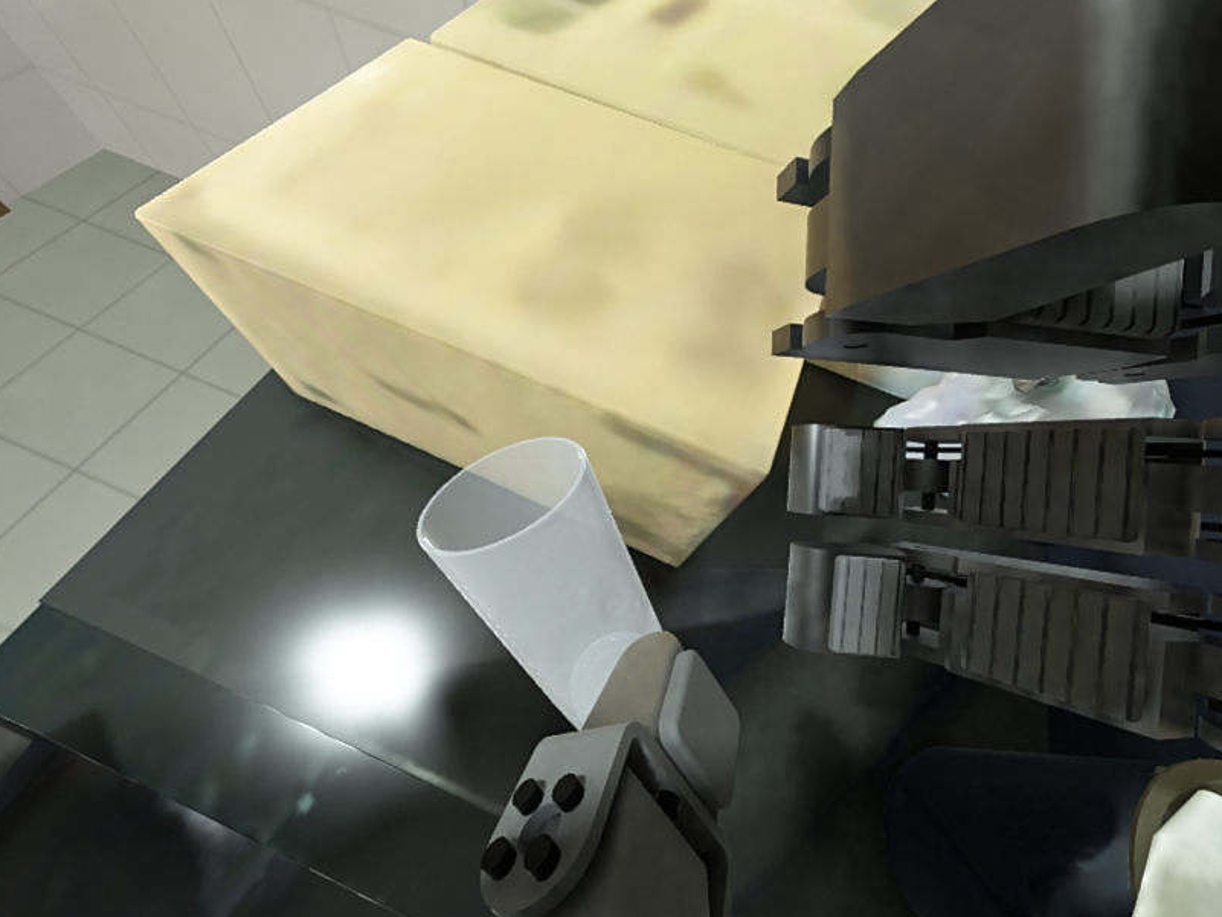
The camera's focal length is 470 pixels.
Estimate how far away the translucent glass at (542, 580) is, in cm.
17.9
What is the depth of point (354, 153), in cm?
24.1
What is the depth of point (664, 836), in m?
0.065
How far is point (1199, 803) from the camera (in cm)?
14.5
